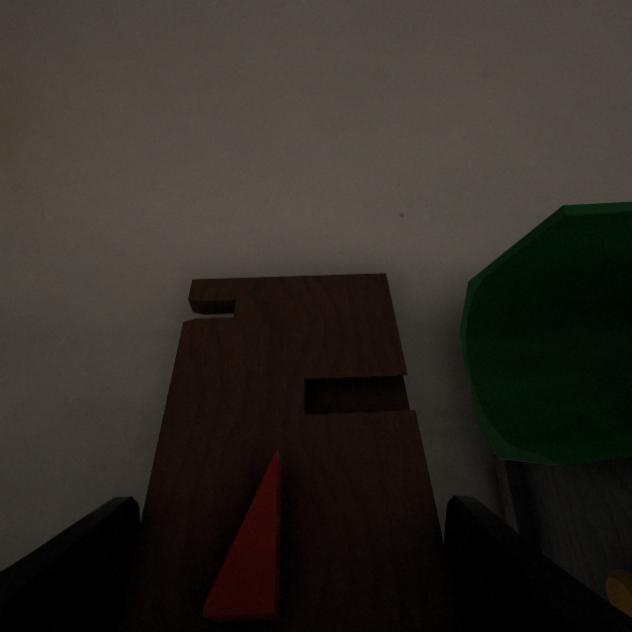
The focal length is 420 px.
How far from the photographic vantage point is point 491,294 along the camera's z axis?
0.496 ft

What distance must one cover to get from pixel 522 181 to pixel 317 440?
0.19 m

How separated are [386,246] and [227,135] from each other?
9.9 cm

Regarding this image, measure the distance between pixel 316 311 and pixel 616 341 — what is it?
0.403 feet

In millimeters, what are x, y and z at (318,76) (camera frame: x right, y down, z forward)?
(2, -130, 229)

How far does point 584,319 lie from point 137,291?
0.19 m

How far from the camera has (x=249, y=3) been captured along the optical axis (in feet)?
0.78

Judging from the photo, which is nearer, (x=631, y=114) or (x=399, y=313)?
(x=399, y=313)

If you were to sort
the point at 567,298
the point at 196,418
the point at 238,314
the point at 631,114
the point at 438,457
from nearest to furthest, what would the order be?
1. the point at 196,418
2. the point at 238,314
3. the point at 567,298
4. the point at 438,457
5. the point at 631,114

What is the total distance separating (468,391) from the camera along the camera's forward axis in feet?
0.63

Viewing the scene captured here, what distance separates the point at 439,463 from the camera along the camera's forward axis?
181 millimetres

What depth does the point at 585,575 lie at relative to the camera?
0.14m

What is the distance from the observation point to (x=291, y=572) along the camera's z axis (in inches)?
3.51

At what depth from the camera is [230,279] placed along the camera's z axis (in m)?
0.15

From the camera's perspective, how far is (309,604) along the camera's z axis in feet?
0.28

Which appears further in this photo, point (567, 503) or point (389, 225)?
point (389, 225)

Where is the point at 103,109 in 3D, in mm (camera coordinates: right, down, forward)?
(-107, -103, 211)

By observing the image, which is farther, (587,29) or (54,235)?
(587,29)

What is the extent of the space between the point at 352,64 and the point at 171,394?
208mm

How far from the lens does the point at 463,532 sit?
0.268 feet

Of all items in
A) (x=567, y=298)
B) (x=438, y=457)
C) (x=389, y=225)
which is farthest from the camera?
(x=389, y=225)

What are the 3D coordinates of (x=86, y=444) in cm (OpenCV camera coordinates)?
(-9.3, 5.2, 17.1)

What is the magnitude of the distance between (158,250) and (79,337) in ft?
0.17
